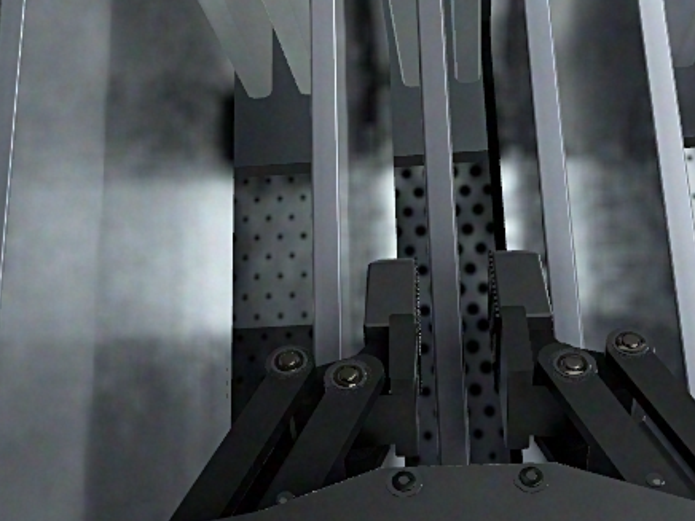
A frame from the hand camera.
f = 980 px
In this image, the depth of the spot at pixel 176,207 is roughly 12.9 inches.
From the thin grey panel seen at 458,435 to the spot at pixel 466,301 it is 9.0 inches.
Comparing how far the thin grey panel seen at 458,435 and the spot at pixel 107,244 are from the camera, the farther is the spot at pixel 107,244.
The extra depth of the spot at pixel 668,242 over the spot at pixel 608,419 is 1.8 inches.
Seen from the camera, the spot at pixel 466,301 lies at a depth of 16.0 inches.
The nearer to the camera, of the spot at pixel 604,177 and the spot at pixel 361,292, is the spot at pixel 361,292.
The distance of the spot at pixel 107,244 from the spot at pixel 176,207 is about 2.7 inches.
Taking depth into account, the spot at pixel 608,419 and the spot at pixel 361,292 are 3.9 inches apart.
